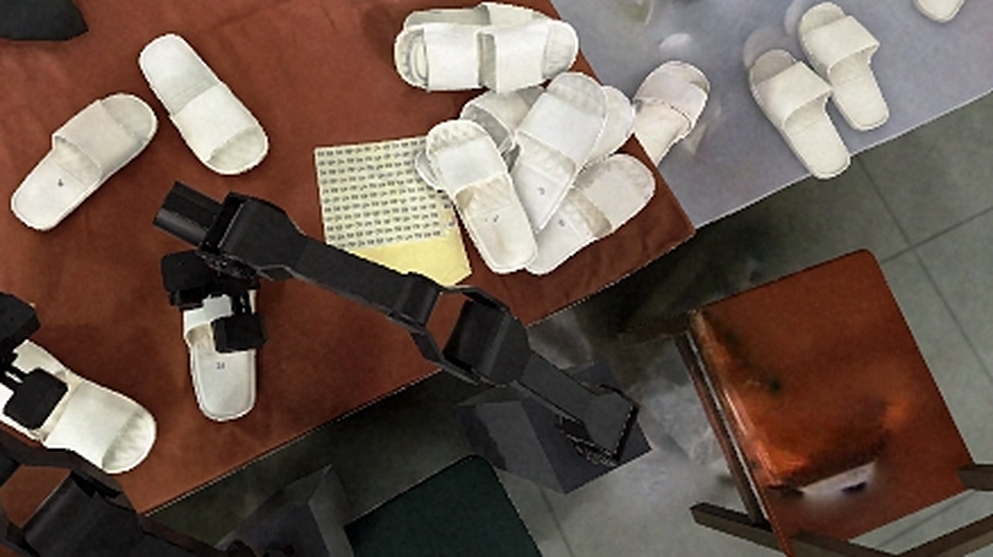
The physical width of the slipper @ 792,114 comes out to 110 millimetres.
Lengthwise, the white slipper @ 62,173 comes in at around 236 millimetres.
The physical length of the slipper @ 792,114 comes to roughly 240 millimetres.
